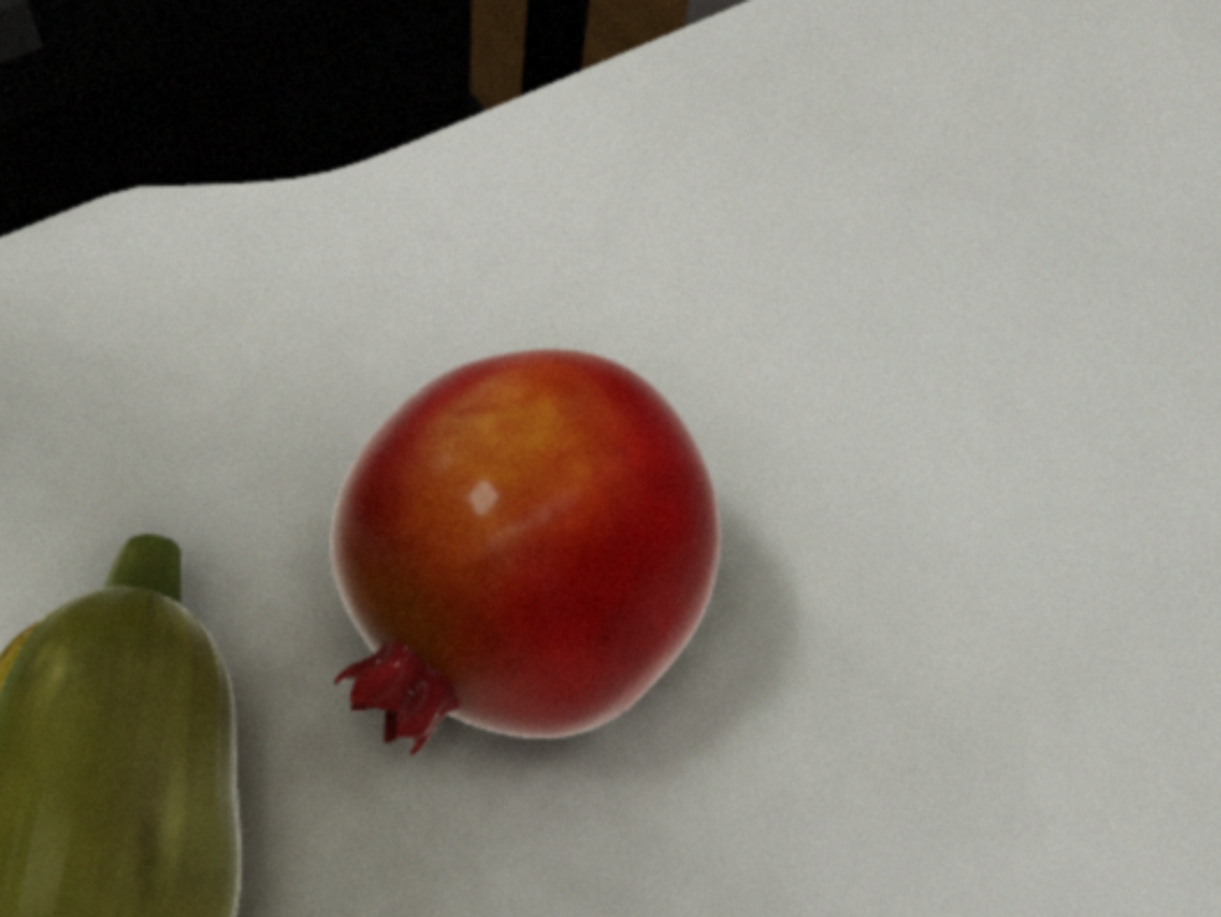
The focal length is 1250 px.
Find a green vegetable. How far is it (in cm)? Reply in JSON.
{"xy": [61, 848], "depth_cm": 20.4}
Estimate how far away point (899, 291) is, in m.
0.341
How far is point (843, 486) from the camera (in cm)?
30.6
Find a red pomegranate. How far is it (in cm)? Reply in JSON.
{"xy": [470, 553], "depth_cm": 21.7}
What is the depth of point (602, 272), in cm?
34.2
